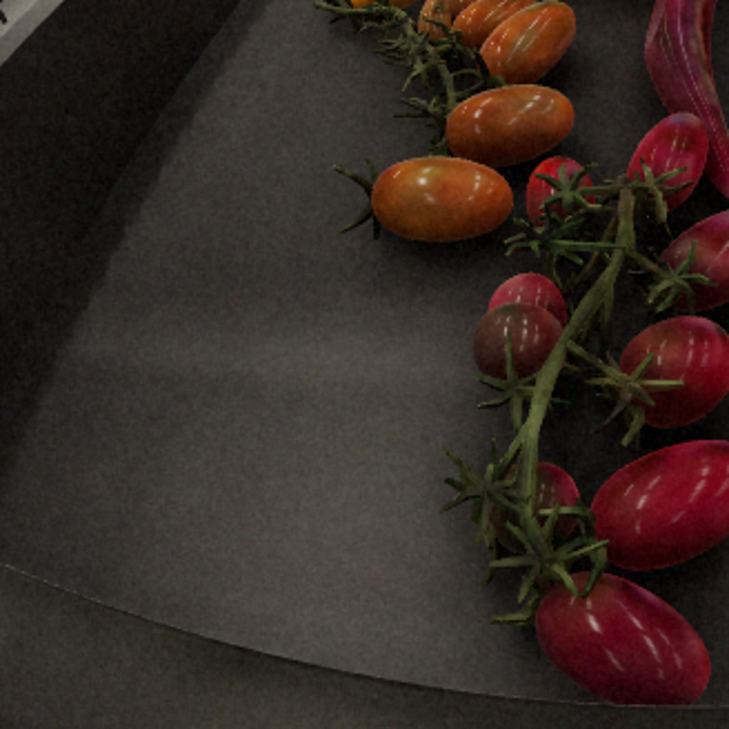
How distant is the red chili pepper seen at (681,78) from the surface at (632,287) (mm)? Just the number.
Answer: 68
How distant is the surface at (265,70) from the surface at (116,247) (mm)? Just the number.
Answer: 103
How distant is the surface at (578,116) from the surface at (18,58) (mm)? Just the number.
Answer: 190
How distant is the surface at (585,501) from the surface at (598,12) (mm)? Just the number.
Answer: 192
